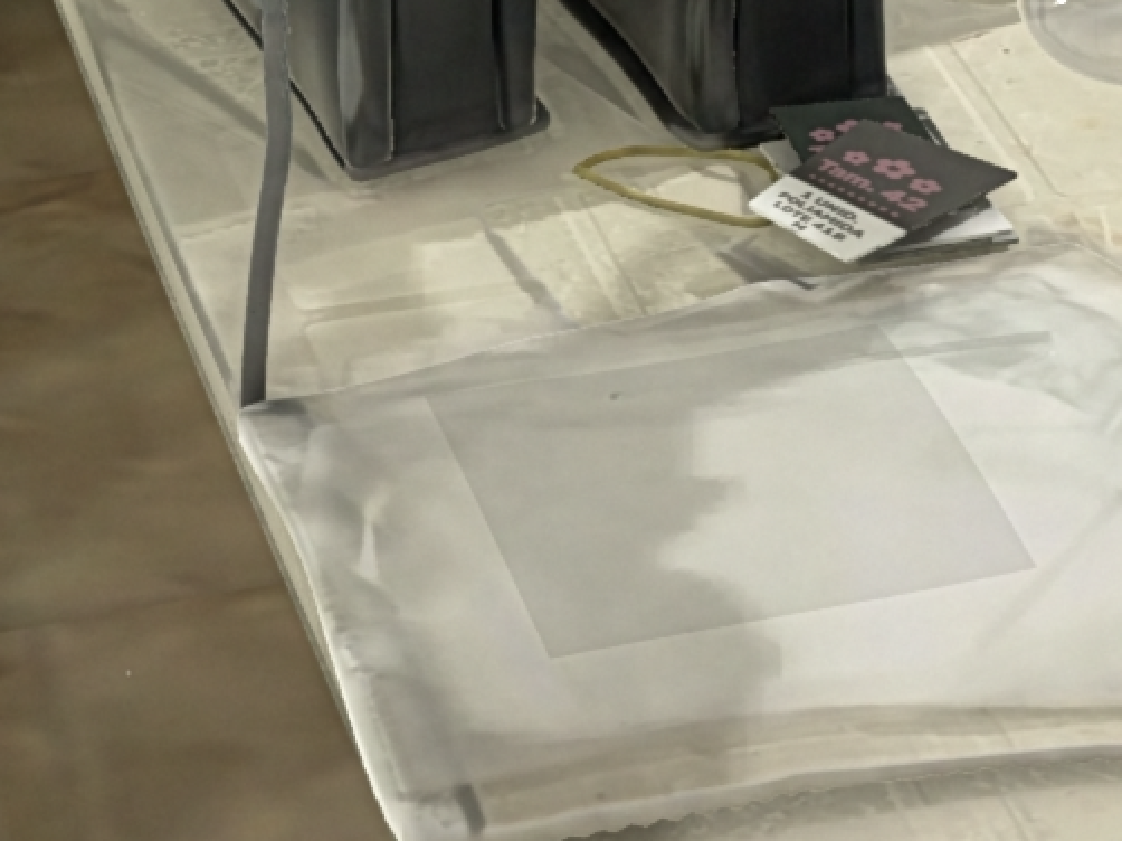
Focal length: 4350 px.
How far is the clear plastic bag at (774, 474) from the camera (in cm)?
108.1
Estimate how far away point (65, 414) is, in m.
2.487
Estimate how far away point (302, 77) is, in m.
1.225
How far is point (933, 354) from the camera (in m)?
1.116
